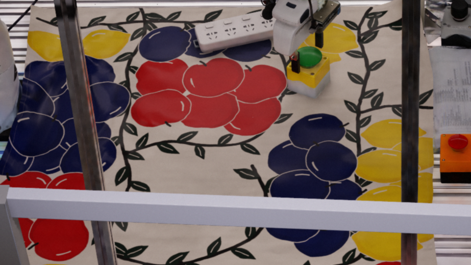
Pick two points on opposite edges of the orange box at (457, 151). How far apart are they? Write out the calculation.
Physical size ≈ 10.3 cm
Endpoints: (457, 133), (457, 183)
Apparent size = 183 - 133 = 50 px
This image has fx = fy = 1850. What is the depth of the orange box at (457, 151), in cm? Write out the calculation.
Distance from the camera = focal length * physical size / apparent size = 1850 * 10.3 / 50 = 381.1 cm
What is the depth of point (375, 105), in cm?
393.0
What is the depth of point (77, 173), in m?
3.847
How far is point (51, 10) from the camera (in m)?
4.215
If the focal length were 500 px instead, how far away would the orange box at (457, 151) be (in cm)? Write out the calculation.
Distance from the camera = focal length * physical size / apparent size = 500 * 10.3 / 50 = 103.0 cm
